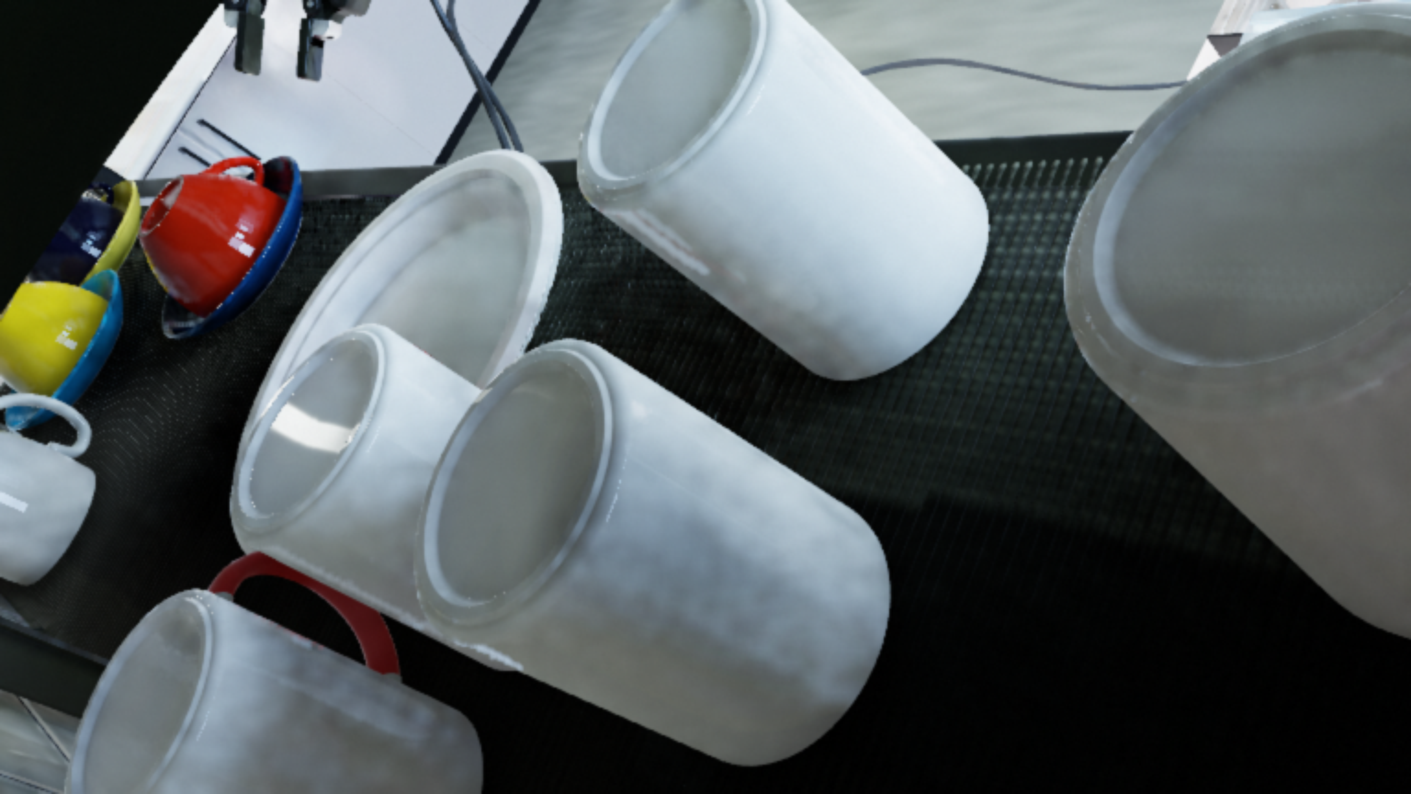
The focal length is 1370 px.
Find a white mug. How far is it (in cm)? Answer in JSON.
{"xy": [564, 502], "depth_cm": 31.7}
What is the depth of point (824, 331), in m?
0.409
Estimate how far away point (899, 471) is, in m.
0.402
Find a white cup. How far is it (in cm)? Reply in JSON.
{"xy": [61, 491], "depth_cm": 84.6}
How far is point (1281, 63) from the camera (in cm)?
23.7
